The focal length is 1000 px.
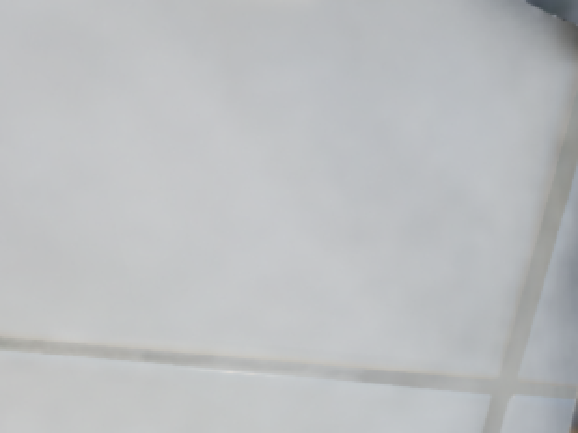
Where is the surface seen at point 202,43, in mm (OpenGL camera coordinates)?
(-11, 23, -139)

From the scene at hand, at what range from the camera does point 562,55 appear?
0.135 metres

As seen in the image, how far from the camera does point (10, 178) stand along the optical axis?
0.154 metres

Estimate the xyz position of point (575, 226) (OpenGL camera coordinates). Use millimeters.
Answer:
(44, -1, -150)

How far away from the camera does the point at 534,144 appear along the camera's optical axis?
0.143 m

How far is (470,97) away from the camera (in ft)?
0.458

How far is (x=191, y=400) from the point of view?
0.583 ft

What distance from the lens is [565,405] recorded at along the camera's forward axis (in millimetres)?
171

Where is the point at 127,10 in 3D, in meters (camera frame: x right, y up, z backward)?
(-0.020, 0.026, -0.138)

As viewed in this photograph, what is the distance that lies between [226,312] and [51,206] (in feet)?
0.104

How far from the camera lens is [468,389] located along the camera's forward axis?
0.562 ft

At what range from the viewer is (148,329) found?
169 millimetres

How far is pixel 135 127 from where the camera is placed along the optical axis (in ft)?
0.484
